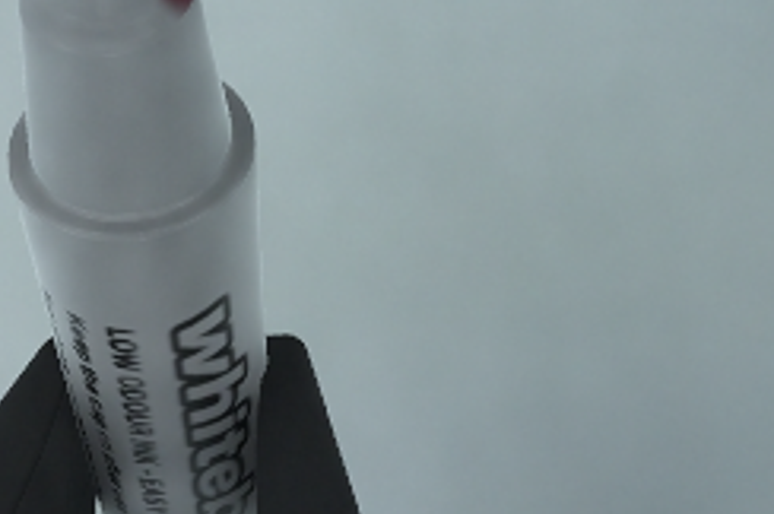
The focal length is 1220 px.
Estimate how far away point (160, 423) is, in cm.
9.1
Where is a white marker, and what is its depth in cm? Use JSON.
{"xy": [137, 103], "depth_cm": 7.1}
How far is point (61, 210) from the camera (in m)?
0.077
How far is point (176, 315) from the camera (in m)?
0.082
